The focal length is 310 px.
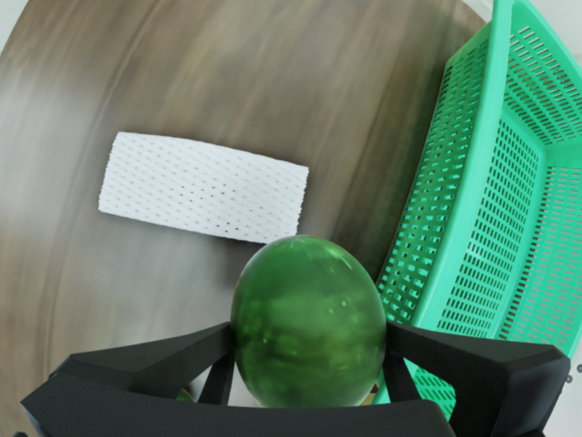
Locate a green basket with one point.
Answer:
[451, 253]

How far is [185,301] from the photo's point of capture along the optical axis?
0.21 meters

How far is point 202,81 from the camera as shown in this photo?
0.20m

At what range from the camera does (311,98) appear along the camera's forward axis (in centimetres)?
22.6

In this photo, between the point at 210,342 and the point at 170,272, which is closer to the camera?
the point at 210,342

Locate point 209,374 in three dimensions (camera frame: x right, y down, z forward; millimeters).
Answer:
(-29, 56, 99)

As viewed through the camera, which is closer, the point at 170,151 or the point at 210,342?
the point at 210,342

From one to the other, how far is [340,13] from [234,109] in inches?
5.08

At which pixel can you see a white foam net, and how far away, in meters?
(162, 159), 0.192 meters

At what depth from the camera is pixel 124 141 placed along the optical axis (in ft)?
0.60

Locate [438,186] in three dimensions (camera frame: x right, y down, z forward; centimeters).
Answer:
(10.4, -2.3, 20.2)

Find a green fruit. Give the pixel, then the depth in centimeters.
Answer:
(326,300), 8.9 centimeters

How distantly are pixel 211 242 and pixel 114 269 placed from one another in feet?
0.25

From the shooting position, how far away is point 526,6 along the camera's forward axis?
155 millimetres

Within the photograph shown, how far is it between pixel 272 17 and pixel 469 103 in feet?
0.54

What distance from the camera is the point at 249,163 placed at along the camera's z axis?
20.8 cm

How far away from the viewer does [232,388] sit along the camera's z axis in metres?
0.23

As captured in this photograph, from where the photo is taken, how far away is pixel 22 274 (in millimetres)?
177

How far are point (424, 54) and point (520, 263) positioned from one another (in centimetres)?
26.3
